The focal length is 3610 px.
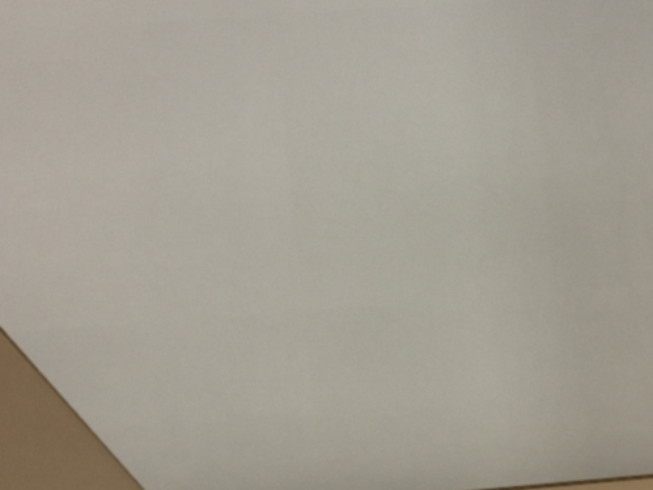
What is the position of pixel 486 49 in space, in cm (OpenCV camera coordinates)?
(1.8, -2.2, 41.0)

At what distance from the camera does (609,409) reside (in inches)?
15.55

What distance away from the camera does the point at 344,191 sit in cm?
40.2

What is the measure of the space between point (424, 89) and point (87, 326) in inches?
1.86

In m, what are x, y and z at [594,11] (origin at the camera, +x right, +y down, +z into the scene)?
(0.031, -0.027, 0.412)

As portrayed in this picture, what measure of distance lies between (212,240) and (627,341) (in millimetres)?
47

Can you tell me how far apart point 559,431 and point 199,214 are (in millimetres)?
47

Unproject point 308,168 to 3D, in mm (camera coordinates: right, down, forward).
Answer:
(-2, -9, 403)

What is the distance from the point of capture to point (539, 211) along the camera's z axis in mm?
403

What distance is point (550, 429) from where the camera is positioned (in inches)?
15.50

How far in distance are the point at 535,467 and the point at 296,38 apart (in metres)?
0.057

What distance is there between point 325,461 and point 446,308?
0.073 ft

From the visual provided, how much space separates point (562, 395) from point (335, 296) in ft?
0.089

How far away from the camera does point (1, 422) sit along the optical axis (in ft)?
0.937

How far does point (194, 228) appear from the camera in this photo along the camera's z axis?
400 mm

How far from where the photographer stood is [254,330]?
1.299ft

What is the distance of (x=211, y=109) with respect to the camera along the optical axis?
40.5 centimetres

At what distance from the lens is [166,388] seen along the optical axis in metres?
0.393
